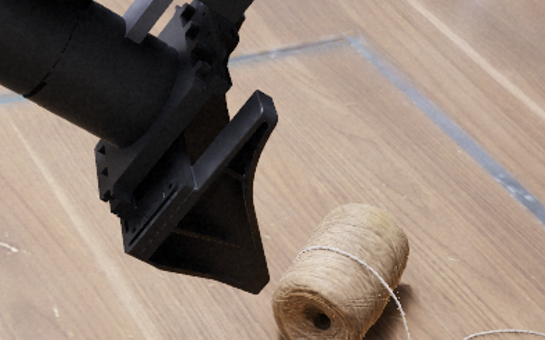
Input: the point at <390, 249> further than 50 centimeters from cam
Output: yes
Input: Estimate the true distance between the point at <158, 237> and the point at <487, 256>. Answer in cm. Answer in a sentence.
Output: The segment joining the point at <158, 237> and the point at <487, 256> has a length of 46.1 centimeters.
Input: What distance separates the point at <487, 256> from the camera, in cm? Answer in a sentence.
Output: The point at <487, 256> appears at a camera distance of 104.9 centimeters.
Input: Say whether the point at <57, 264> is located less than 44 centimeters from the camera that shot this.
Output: no
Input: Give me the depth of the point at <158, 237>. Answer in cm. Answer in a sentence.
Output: The camera sees the point at <158, 237> at a depth of 64.6 centimeters.
